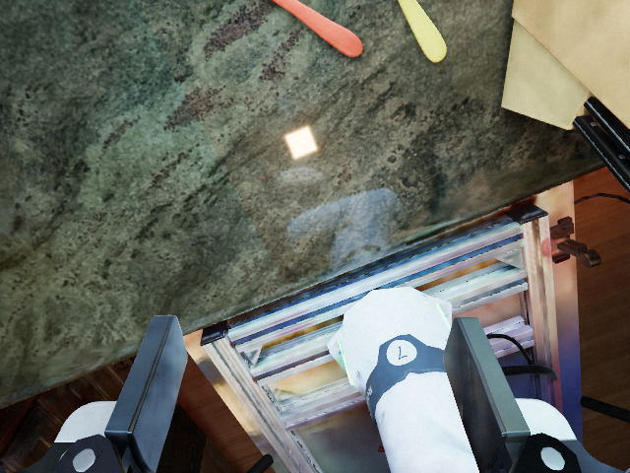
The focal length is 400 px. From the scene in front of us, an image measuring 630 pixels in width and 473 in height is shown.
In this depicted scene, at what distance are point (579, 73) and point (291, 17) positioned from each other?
252 mm

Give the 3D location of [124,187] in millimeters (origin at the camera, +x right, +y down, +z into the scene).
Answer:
(-208, -53, 433)

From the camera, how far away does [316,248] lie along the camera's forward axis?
49.8 centimetres

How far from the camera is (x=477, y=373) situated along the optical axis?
0.105 m

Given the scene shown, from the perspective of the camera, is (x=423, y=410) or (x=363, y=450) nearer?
(x=423, y=410)

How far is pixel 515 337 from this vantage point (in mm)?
621

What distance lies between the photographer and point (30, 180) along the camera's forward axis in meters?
0.418

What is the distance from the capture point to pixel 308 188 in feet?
1.506

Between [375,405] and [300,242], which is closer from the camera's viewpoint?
[375,405]

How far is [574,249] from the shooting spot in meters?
0.515

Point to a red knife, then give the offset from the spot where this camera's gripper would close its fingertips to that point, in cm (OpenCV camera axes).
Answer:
(337, 37), offset (2.1, -21.6, 24.6)

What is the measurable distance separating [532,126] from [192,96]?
37.7cm

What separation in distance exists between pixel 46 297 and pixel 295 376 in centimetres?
38.1

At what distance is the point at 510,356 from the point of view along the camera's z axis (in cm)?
70.2

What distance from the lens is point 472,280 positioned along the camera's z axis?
0.591 m

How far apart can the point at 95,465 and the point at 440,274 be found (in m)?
0.511

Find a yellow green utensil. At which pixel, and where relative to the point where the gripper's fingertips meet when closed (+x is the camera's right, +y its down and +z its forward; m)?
(434,53), offset (0.120, -0.209, 0.263)

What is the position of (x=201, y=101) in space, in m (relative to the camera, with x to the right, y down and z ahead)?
(-0.115, -0.137, 0.401)

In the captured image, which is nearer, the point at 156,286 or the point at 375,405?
the point at 375,405
